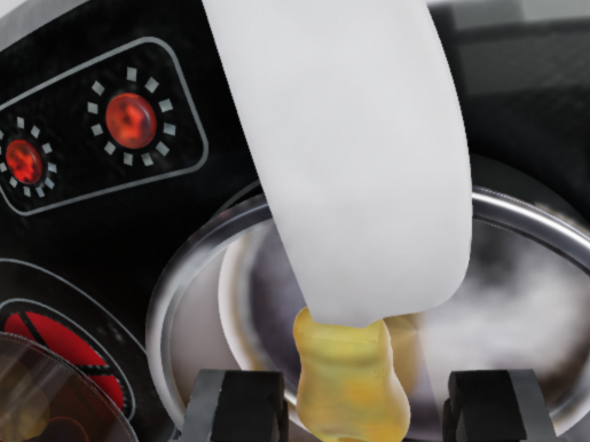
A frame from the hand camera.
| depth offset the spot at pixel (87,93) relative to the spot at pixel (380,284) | 3.1 cm |
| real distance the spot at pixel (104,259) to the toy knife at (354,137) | 9.2 cm |
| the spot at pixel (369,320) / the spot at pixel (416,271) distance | 1.5 cm |
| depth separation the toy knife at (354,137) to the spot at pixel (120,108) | 4.6 cm |
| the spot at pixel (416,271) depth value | 6.8 cm |
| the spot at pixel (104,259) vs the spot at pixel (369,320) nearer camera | the spot at pixel (369,320) |
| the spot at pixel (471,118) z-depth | 8.3 cm |
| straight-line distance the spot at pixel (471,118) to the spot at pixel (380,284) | 3.3 cm |
